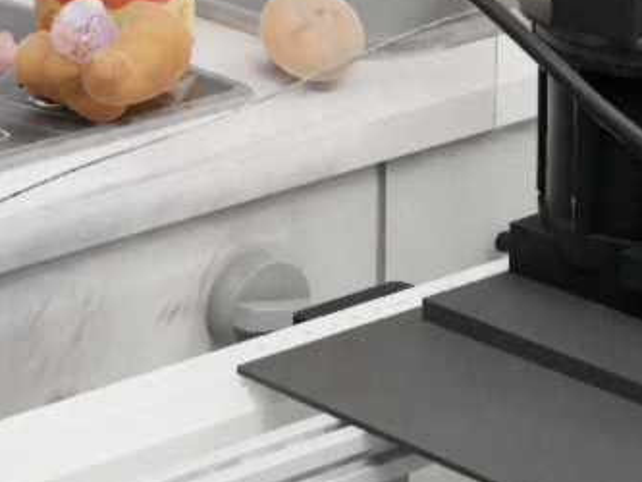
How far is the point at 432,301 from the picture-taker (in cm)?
119.9

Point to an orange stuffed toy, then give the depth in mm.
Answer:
(99,56), 1328 mm

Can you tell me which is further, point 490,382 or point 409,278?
point 409,278

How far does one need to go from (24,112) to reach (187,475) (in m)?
0.302

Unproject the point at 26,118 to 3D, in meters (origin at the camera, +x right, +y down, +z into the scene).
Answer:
(-0.110, -0.046, 1.360)

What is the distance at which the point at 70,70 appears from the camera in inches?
52.72

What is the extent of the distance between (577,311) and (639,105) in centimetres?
7.3

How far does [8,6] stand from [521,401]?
43.0cm

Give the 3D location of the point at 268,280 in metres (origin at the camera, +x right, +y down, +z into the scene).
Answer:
(-0.019, 0.015, 1.349)

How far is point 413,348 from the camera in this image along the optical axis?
118.1 centimetres

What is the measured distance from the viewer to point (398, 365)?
116.7 cm

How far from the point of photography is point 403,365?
3.830ft

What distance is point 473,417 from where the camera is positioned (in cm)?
112.8

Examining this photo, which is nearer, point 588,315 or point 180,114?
point 588,315

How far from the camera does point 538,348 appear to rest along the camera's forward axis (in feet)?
3.824

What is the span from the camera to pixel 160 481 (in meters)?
1.091

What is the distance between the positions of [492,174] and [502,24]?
28.8 cm

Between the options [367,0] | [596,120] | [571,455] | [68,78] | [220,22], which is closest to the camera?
[571,455]
